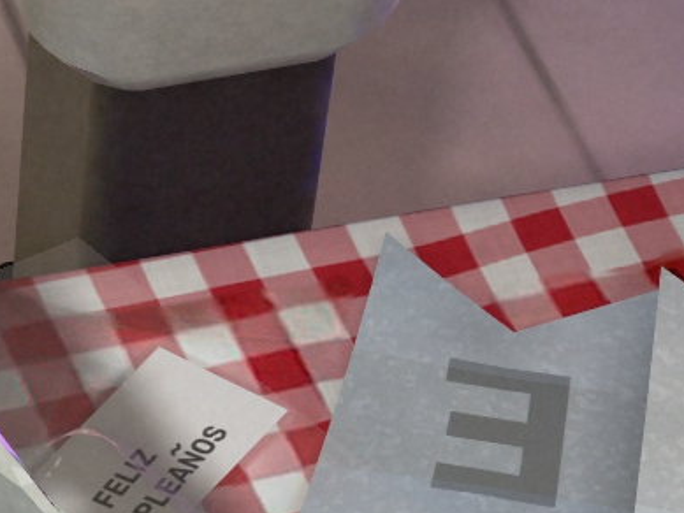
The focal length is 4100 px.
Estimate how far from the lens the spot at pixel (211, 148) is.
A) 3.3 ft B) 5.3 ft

B

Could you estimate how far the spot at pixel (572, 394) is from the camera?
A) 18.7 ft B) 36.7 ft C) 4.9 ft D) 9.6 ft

C

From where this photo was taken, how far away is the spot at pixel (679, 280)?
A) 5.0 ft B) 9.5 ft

A

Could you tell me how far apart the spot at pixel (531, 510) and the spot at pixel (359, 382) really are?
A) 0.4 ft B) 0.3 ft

B

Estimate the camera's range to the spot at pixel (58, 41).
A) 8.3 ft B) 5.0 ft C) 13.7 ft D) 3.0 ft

B

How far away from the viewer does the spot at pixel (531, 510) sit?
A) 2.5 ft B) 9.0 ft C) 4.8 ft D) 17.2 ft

C

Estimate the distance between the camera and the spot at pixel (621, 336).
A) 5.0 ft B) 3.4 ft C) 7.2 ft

A

